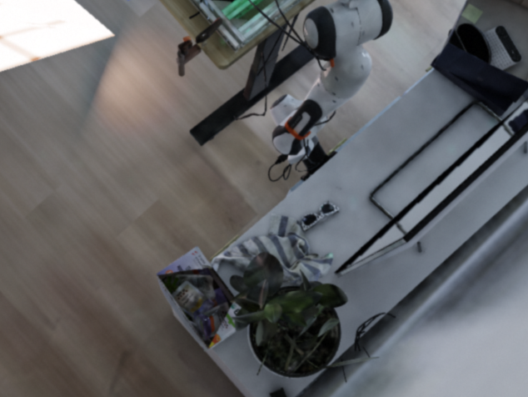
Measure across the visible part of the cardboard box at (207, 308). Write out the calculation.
Actual size ≈ 25.0 cm
Opposite edges: (174, 261), (227, 336)
Apparent size = √((227 − 174)² + (336 − 261)²) = 92 px
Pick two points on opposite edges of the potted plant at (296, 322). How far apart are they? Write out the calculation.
Actual size ≈ 34.0 cm
Opposite edges: (262, 251), (320, 370)
Apparent size = √((320 − 262)² + (370 − 251)²) = 132 px
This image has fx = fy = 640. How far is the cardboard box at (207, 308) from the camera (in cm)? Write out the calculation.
Distance = focal length × actual size ÷ apparent size = 640 × 25.0 ÷ 92 = 173.9 cm
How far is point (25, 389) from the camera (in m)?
2.408
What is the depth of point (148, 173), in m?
2.533
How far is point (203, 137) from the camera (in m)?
2.482
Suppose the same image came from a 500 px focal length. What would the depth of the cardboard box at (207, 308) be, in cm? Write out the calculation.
Distance = focal length × actual size ÷ apparent size = 500 × 25.0 ÷ 92 = 135.9 cm
